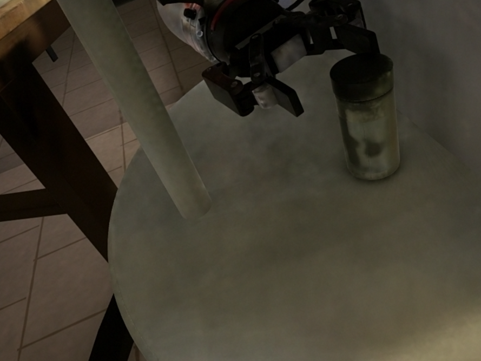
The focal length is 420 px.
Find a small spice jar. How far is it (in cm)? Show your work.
Pixel: (369, 138)
Endpoints: (342, 139), (397, 129)
Apparent size = √((397 - 342)² + (139 - 129)²) = 56 px
Physical size ≈ 4.2 cm
Distance from the camera = focal length · physical size / apparent size = 420 · 4.2 / 56 = 31.5 cm
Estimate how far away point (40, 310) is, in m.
1.144
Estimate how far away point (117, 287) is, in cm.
33.0
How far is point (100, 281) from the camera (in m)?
1.164
